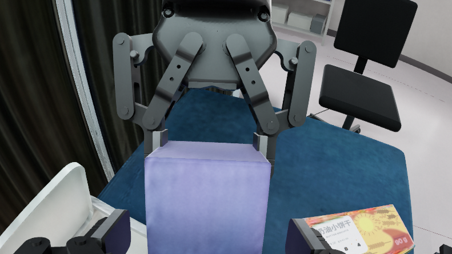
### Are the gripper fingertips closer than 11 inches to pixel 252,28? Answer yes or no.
yes

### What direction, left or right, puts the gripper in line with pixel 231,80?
right

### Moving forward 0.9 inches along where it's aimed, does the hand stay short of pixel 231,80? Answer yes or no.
yes

